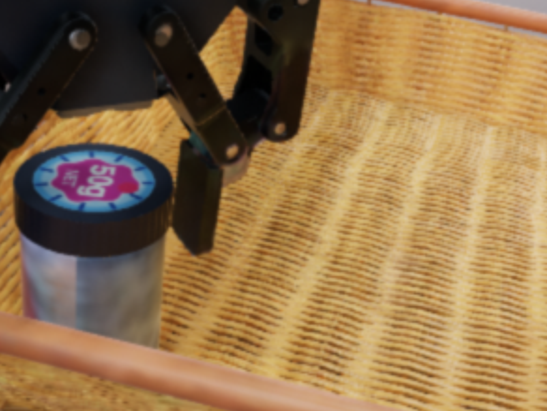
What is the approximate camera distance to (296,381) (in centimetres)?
36.5

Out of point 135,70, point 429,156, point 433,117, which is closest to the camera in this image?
point 135,70

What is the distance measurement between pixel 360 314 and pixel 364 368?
4.1 centimetres

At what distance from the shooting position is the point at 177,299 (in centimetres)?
40.2

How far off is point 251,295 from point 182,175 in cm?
8.3

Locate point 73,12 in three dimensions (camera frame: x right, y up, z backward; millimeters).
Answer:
(-55, 53, -272)

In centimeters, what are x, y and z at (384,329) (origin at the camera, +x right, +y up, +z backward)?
(4.7, -5.2, -40.6)

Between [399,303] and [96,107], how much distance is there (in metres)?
0.184

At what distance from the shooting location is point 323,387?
37.0 cm

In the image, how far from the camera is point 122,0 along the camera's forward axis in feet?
0.917

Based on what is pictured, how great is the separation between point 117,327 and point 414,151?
267mm

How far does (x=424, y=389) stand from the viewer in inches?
14.75

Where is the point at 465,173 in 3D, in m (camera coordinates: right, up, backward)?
(0.106, 0.017, -0.533)

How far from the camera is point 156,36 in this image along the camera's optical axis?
283 millimetres

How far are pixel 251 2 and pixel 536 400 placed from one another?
0.630ft

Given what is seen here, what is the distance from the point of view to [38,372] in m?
0.295

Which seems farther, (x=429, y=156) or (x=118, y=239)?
(x=429, y=156)

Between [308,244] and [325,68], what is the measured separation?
0.603 feet

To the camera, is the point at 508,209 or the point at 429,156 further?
the point at 429,156

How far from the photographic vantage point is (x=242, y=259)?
0.437 meters

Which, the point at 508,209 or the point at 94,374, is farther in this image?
the point at 508,209

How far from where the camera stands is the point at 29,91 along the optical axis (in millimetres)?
273

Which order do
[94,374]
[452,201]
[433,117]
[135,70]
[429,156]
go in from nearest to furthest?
[94,374], [135,70], [452,201], [429,156], [433,117]
